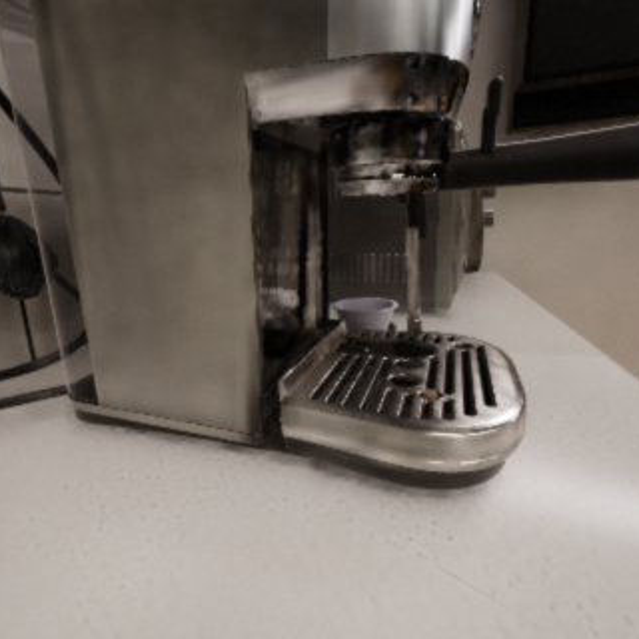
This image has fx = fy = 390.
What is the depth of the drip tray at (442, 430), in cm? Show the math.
Real span ≈ 13.7 cm
Edge pixels: (279, 391), (524, 421)
Span in the image = √((524 − 279)² + (421 − 391)²) = 247 px
Distance from the camera = focal length × real span / span in the image = 390 × 13.7 / 247 = 21.6 cm
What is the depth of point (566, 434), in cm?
26.7
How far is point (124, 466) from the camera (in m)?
0.259
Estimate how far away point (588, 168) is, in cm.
21.9
